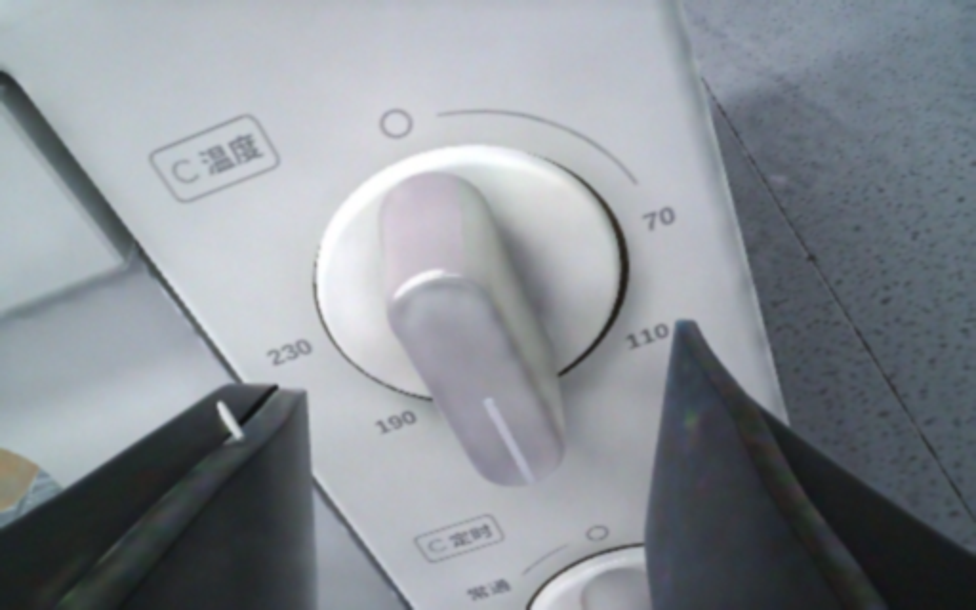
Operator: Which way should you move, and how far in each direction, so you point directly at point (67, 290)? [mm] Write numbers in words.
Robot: left forty-seven millimetres, then up six millimetres
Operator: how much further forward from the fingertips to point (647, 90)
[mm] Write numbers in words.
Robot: twenty-six millimetres
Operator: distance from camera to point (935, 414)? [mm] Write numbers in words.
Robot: two hundred fifty-seven millimetres
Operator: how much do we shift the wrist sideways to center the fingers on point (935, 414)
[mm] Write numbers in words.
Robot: right one hundred twenty-one millimetres
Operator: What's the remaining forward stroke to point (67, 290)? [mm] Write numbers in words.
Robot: twenty-five millimetres
